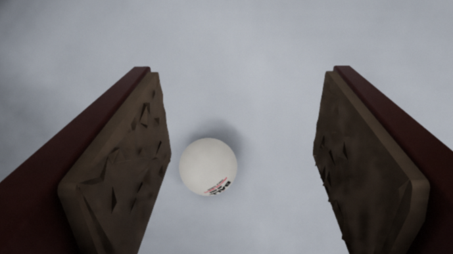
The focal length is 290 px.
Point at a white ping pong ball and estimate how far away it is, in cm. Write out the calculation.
Position in the image: (215, 169)
Edge pixels: (178, 166), (237, 166)
Size in the image = 237 - 178 = 59 px
Physical size: about 3.9 cm
Distance = focal length * physical size / size in the image = 290 * 3.9 / 59 = 19.2 cm
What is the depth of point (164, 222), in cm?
24.2
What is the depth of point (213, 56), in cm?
20.1
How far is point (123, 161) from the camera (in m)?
0.04
